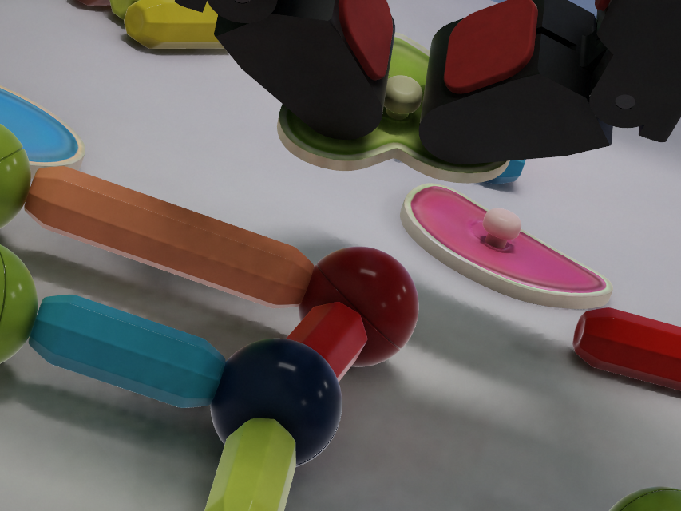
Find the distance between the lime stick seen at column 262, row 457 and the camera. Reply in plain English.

The lime stick seen at column 262, row 457 has a depth from the camera of 78.1 cm.

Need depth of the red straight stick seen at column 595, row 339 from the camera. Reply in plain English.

The scene depth at the red straight stick seen at column 595, row 339 is 95.5 cm.

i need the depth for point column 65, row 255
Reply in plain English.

The depth of point column 65, row 255 is 91.1 cm.

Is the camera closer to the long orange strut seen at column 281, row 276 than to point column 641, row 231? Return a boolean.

true

